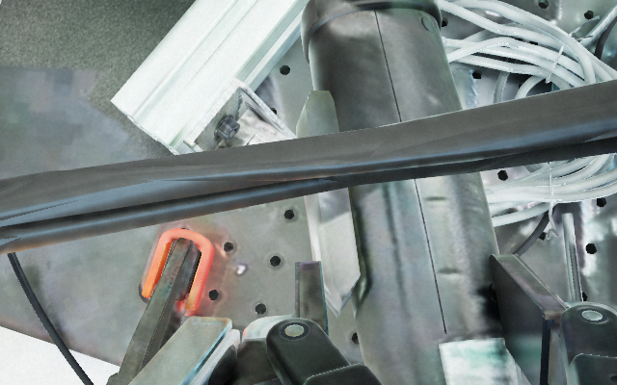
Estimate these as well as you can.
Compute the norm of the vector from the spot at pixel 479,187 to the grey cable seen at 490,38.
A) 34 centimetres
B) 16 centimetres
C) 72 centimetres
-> B
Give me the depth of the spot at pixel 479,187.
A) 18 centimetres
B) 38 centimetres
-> A
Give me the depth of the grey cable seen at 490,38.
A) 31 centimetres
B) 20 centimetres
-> A
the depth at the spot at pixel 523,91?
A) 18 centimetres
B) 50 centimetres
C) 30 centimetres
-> C
